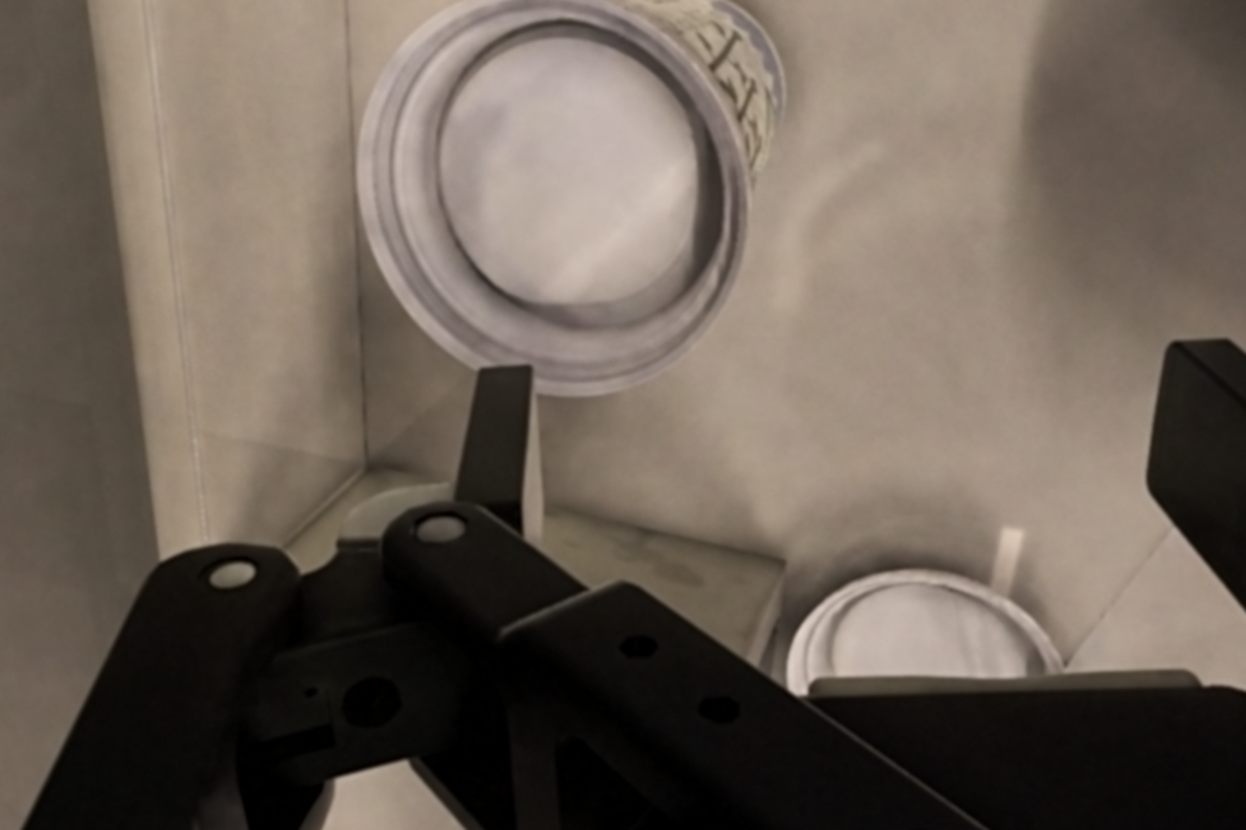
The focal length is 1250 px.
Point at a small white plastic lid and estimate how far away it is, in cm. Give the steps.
Position in the image: (481, 157)
Endpoints: (358, 191), (748, 191)
Span in pixels = 748 - 358 = 390 px
Actual span ~ 9.0 cm
Distance = focal length * actual span / span in pixels = 1250 * 9.0 / 390 = 28.8 cm
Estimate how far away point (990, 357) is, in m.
0.39
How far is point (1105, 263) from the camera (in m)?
0.36
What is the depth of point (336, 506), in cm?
46.2
